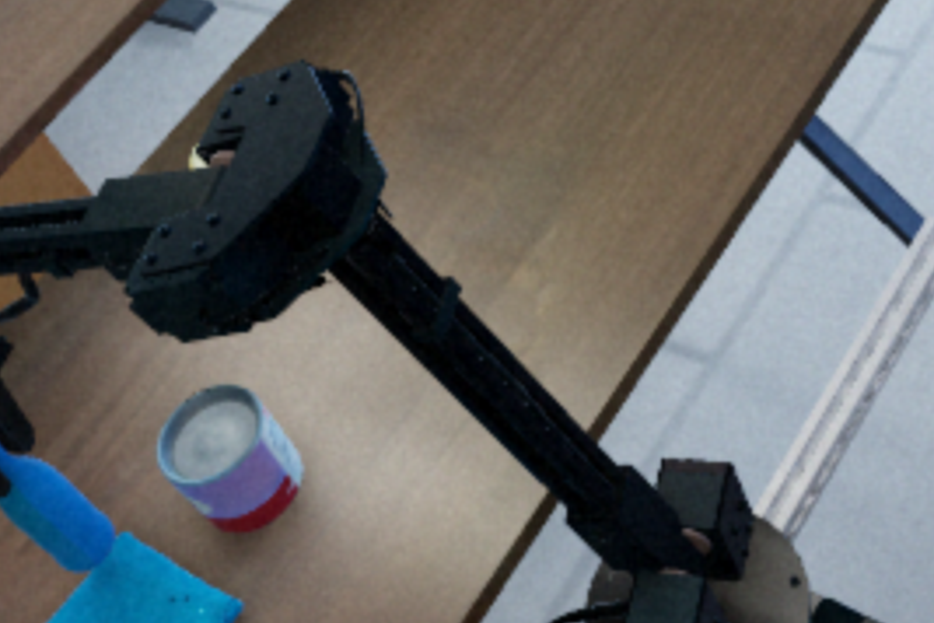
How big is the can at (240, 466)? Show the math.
Physical size ~ 8.4 cm
Edges: (180, 406), (284, 510)
Size in pixels = sqrt((284 - 180)**2 + (510 - 406)**2) = 147 px
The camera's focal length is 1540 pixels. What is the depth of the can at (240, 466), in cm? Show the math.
Depth = focal length * physical size / size in pixels = 1540 * 8.4 / 147 = 88.0 cm
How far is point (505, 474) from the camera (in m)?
0.83
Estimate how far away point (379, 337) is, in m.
0.94
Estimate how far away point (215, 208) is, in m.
0.52
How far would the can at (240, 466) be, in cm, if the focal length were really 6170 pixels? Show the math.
Depth = focal length * physical size / size in pixels = 6170 * 8.4 / 147 = 352.6 cm
